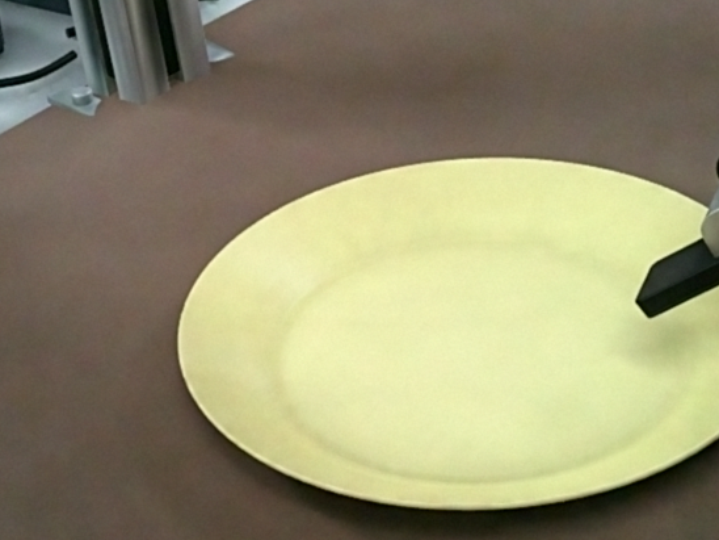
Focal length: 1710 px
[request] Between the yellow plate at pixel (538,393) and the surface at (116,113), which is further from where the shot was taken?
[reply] the surface at (116,113)
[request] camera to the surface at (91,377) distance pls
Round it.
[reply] approx. 22 inches
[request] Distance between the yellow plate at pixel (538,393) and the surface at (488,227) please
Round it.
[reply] approx. 4 inches
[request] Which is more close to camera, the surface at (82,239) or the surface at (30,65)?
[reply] the surface at (82,239)
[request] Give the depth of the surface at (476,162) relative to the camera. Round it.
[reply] approx. 24 inches
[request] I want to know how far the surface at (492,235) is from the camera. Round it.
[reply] approx. 23 inches
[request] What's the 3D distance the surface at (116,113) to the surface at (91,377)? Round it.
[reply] approx. 7 inches
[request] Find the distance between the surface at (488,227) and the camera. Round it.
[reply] approx. 23 inches
